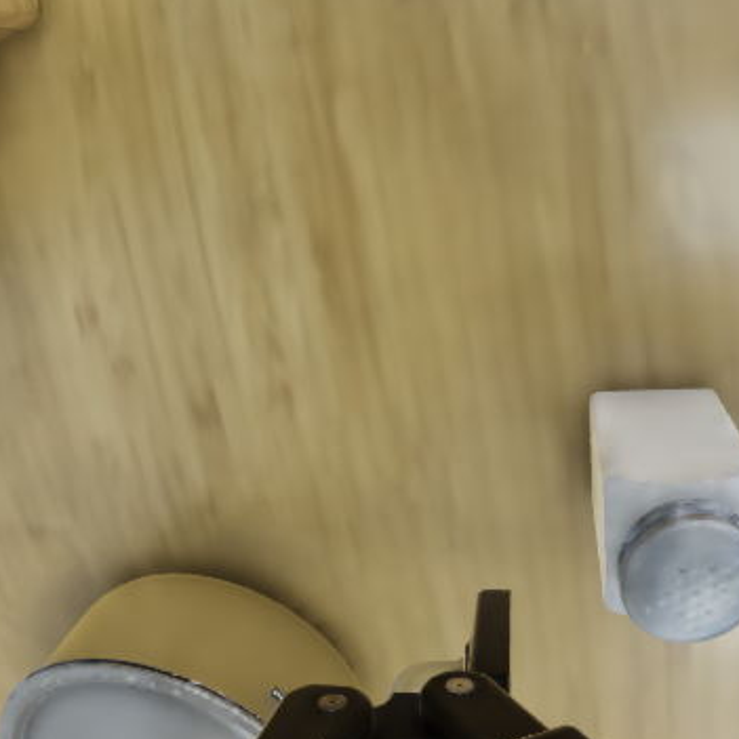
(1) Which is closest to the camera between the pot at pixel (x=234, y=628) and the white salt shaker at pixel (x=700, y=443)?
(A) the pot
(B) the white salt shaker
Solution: B
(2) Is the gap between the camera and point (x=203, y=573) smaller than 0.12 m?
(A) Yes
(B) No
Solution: B
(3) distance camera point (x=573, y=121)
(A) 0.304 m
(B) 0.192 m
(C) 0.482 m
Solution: B
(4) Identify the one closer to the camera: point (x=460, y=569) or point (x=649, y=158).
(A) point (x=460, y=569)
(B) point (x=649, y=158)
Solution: B
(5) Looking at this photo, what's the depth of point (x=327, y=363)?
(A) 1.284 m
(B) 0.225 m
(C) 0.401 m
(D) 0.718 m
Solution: B
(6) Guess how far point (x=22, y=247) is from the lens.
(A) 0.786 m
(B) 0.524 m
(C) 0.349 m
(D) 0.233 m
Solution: D
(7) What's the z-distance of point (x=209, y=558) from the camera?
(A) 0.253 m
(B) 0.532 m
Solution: A
